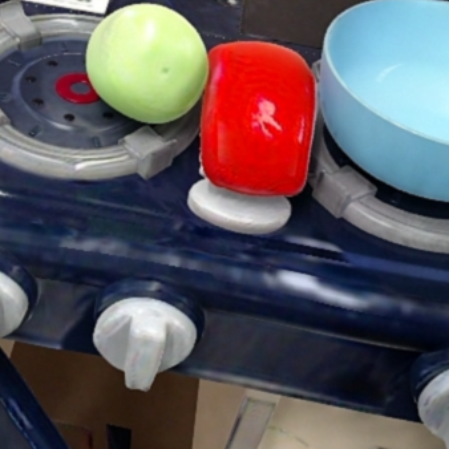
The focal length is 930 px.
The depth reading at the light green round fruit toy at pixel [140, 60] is 25.1 cm.
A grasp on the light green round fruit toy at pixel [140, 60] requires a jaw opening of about 3.4 cm.
